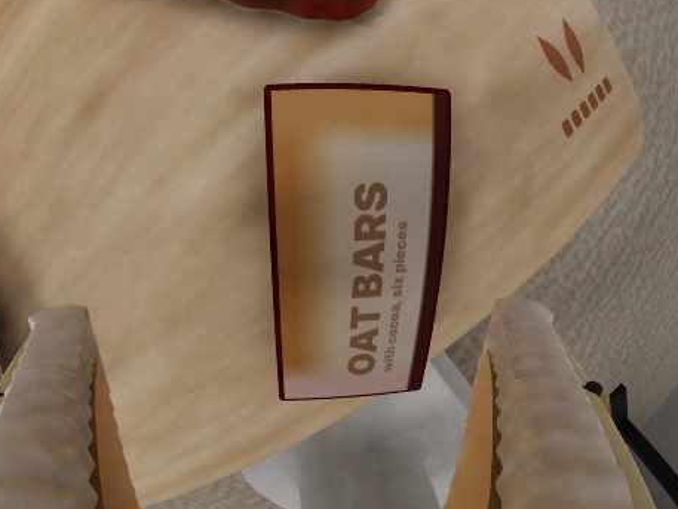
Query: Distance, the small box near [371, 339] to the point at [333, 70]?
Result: 109 mm
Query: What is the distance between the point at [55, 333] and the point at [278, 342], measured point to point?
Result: 82 mm
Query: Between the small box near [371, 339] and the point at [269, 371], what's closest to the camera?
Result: the small box near [371, 339]
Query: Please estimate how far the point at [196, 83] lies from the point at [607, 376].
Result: 1416 mm
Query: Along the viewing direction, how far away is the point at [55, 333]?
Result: 47 mm
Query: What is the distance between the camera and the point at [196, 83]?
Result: 124 mm
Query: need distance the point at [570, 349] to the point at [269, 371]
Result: 1007 mm
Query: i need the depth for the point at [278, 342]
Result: 122 mm
